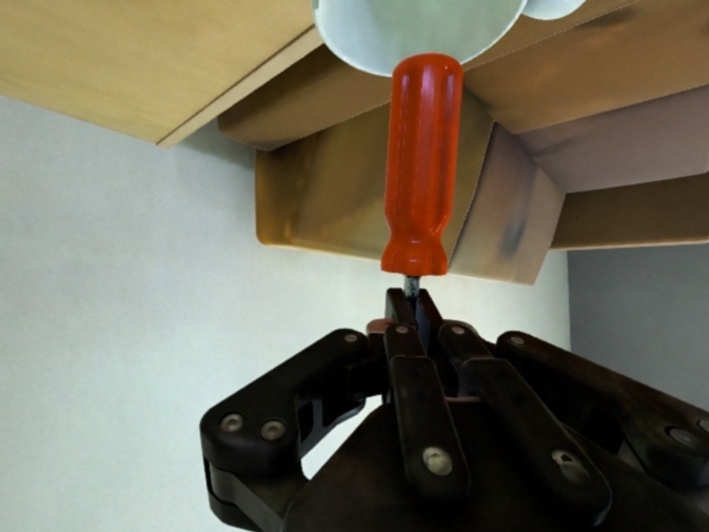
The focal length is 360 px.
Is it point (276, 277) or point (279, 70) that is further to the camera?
point (276, 277)

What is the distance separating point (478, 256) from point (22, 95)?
1.116 meters

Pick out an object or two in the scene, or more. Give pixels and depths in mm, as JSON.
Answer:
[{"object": "screwdriver", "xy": [430, 170], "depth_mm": 138}]

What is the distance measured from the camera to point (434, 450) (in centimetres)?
7.2

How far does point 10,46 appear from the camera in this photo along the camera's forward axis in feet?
1.049

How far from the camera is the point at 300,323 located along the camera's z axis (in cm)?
96.9

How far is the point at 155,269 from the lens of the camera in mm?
695

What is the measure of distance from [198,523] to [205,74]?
841 millimetres

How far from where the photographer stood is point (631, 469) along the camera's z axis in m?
0.079

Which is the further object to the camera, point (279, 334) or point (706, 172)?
point (706, 172)

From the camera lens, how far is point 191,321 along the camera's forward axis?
0.745 metres

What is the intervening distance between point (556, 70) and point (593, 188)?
3.233ft

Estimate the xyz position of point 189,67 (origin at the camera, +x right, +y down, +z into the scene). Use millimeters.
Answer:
(-166, -199, 350)

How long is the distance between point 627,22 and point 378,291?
0.877 m

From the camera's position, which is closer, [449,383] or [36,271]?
[449,383]

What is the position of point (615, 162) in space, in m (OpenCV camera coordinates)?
(0.888, -0.353, 1.257)

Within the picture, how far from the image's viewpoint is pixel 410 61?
0.135m

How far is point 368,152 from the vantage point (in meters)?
0.670
